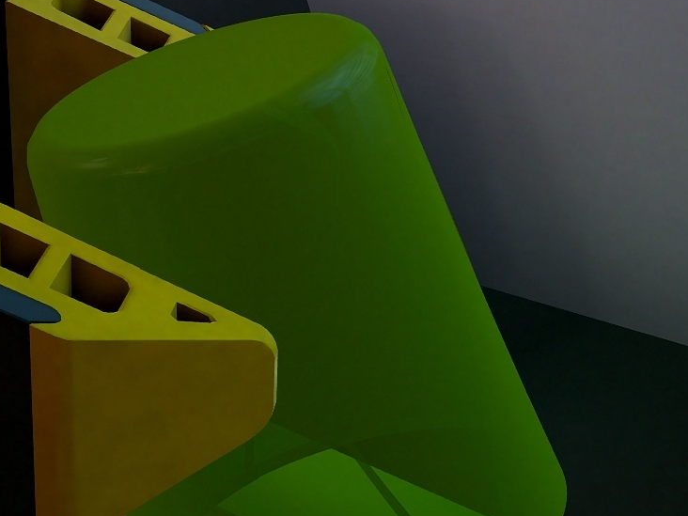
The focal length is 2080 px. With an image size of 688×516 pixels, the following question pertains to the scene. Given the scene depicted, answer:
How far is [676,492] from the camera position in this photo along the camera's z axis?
1.441 m

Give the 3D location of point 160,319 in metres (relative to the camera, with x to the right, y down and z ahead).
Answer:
(-0.025, 0.008, 0.282)

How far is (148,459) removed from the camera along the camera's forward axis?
28.5 cm

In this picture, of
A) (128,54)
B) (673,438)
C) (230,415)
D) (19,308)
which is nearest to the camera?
(19,308)

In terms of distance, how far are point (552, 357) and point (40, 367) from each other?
1398 millimetres

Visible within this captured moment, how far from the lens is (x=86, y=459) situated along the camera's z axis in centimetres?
27.8

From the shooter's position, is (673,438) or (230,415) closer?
(230,415)

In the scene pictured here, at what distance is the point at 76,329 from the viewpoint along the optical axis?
271 millimetres

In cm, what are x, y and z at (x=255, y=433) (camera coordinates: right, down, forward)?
(-1.3, 2.5, 29.5)

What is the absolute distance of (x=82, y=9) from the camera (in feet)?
1.187

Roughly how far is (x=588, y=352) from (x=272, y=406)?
136.4cm

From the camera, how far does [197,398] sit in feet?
0.938

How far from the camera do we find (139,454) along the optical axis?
0.283 meters

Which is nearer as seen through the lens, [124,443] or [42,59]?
[124,443]

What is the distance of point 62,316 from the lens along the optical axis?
273mm

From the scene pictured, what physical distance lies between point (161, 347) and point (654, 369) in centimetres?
134.1

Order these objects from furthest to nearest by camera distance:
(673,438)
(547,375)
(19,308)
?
(547,375)
(673,438)
(19,308)

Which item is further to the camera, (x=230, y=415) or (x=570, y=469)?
(x=570, y=469)

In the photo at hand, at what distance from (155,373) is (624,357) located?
1364 millimetres

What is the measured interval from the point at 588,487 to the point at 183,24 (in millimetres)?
1145

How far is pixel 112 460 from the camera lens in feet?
0.921

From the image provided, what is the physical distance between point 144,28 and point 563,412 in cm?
124.0

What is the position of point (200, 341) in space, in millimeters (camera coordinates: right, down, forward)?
(-19, 11, 282)
